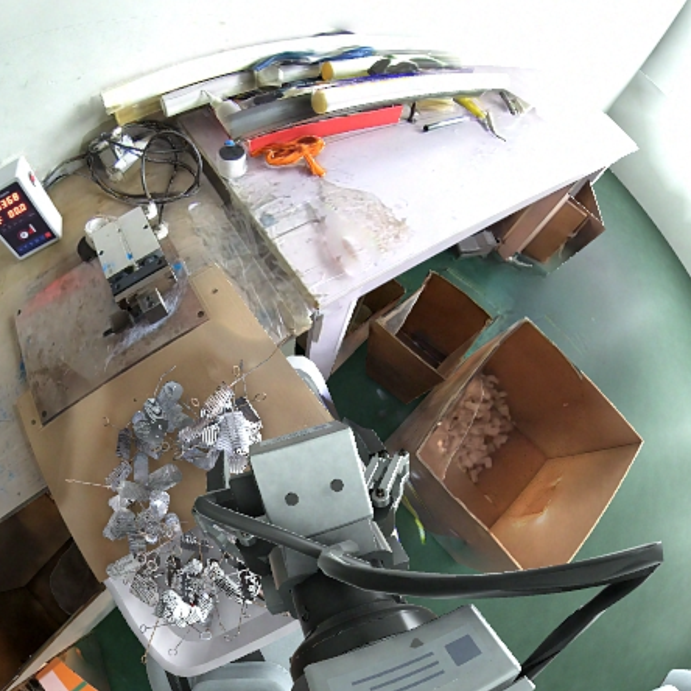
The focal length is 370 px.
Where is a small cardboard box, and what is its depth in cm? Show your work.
Pixel: (397, 358)
Endpoints: (386, 311), (457, 365)
Size in pixels = sqrt((457 - 386)^2 + (365 - 311)^2) = 89 px
Real size ≈ 23.9 cm
Distance = focal length * real size / size in pixels = 370 * 23.9 / 89 = 99.4 cm
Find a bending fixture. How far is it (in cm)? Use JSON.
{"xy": [126, 288], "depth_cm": 46.2}
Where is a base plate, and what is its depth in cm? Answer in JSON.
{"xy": [69, 308], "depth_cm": 47.2}
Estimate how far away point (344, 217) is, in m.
0.584
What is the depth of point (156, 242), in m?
0.488
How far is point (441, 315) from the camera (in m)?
1.143
